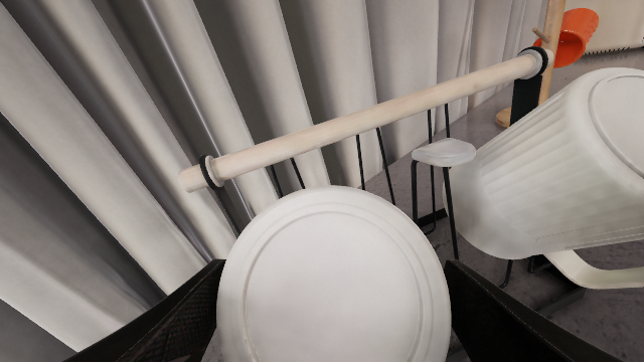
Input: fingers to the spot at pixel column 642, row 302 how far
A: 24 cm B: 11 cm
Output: A
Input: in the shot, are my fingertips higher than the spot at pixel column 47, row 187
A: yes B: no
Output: B
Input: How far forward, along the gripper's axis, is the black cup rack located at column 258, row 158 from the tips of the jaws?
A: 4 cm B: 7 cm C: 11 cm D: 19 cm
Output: A
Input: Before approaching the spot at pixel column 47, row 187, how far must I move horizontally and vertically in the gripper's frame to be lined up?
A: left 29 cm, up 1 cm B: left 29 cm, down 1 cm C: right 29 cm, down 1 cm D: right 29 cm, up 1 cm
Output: B
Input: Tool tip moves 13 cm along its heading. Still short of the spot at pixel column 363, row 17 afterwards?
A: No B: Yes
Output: B
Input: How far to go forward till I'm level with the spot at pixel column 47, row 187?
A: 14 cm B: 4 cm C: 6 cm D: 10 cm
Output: A
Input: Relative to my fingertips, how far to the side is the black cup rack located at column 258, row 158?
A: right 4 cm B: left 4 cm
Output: B
